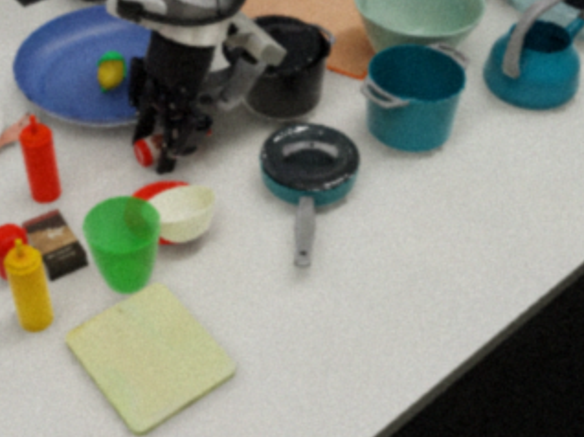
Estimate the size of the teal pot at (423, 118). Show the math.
Actual span ≈ 13.6 cm
Edge pixels: (396, 150), (422, 46)
Span in pixels = √((422 − 396)² + (150 − 46)²) = 107 px
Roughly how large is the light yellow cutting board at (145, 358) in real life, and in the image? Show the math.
Actual span ≈ 11.6 cm
Edge pixels: (101, 392), (196, 320)
Span in pixels = √((196 − 101)² + (392 − 320)²) = 119 px
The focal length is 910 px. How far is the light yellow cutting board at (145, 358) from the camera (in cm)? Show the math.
Distance from the camera = focal length × actual span / span in pixels = 910 × 11.6 / 119 = 88.7 cm
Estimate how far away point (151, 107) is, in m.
1.07
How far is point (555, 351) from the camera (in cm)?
177.0
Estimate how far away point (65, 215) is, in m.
1.01
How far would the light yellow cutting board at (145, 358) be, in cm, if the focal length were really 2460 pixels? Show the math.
Distance from the camera = focal length × actual span / span in pixels = 2460 × 11.6 / 119 = 239.8 cm
